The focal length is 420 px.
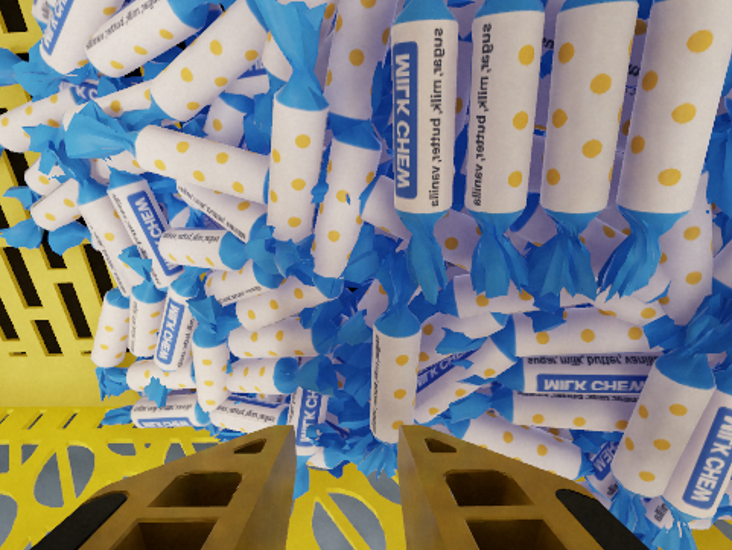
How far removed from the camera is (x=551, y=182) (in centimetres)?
8.0

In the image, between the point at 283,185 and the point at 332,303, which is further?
the point at 332,303

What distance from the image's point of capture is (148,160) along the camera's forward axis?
4.17 inches

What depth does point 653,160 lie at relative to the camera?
0.073 m

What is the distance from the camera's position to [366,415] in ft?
0.431

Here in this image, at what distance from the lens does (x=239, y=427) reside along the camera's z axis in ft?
0.486

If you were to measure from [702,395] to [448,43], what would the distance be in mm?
91

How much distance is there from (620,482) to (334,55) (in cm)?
12.6

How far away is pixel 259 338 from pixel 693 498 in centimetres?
12.1

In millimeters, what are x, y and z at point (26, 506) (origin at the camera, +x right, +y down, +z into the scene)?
(-125, 85, 154)

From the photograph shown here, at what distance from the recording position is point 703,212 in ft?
0.281

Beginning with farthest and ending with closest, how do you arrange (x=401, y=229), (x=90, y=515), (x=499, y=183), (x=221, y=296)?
(x=221, y=296)
(x=401, y=229)
(x=499, y=183)
(x=90, y=515)

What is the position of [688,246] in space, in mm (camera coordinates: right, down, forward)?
(68, -6, 88)

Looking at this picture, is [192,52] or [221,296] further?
[221,296]

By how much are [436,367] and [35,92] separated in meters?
0.147

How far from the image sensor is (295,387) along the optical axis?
13.1 cm

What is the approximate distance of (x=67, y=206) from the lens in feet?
0.470

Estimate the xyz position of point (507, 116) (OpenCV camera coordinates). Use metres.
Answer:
(0.025, -0.028, 0.074)

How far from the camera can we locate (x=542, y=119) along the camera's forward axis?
85 millimetres

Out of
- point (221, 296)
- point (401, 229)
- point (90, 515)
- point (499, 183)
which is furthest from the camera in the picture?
point (221, 296)

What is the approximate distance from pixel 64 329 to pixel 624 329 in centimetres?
20.8

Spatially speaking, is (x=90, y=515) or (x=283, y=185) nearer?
(x=90, y=515)
